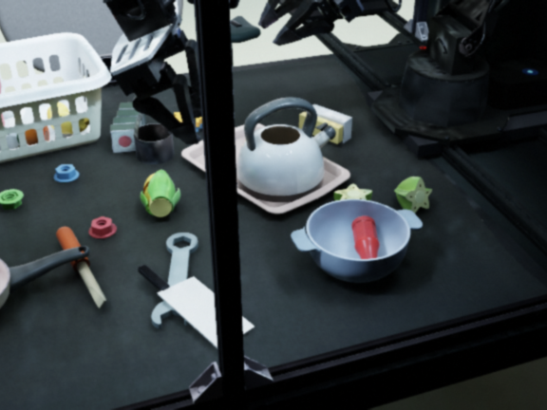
### Between the white kettle near (284, 172) and the round dish near (336, 238), what's the distance? Give it in centimetres.
12.2

### what is distance of the white kettle near (284, 172) to the camera
Give it in centimetres.
96.6

### How far is the white toy cleaver near (186, 295) from where the picture was taken? Give it in centimetres.
82.0

### Which is the far one, the point at (283, 173) or the point at (413, 41)?
point at (413, 41)

### In this image, which is closer: the point at (463, 328) or the point at (397, 209)?
point at (463, 328)

### For this image, is the camera closer to the point at (183, 178) or not, when compared with the round dish near (336, 238)? (Y/N)
N.

